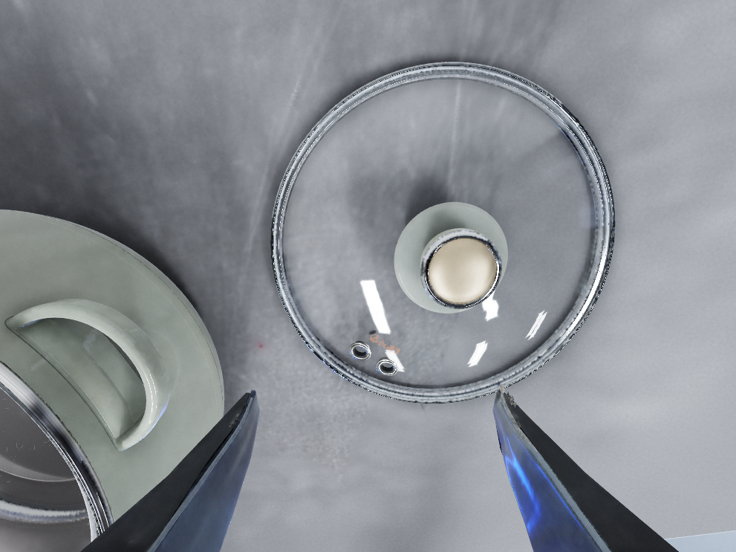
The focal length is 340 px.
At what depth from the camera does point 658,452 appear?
0.976 ft

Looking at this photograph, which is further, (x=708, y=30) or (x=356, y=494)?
(x=356, y=494)

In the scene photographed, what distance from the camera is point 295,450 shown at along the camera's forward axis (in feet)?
0.97

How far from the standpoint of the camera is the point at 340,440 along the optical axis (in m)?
0.29

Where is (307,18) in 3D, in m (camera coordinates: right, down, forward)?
(-0.038, -0.160, 0.214)

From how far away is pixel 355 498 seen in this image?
1.011ft

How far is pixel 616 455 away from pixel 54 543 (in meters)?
0.43

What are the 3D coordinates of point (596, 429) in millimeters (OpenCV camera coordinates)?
(192, 130, 291)

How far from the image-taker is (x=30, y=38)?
216 millimetres

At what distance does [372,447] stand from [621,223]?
0.26 metres

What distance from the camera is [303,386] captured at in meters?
0.28

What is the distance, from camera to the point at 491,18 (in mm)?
215

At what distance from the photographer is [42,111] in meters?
0.23

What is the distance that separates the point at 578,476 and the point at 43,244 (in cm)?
25.2

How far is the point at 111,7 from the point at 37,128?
0.09 meters

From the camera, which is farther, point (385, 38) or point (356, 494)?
point (356, 494)

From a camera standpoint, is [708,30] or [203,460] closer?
[203,460]
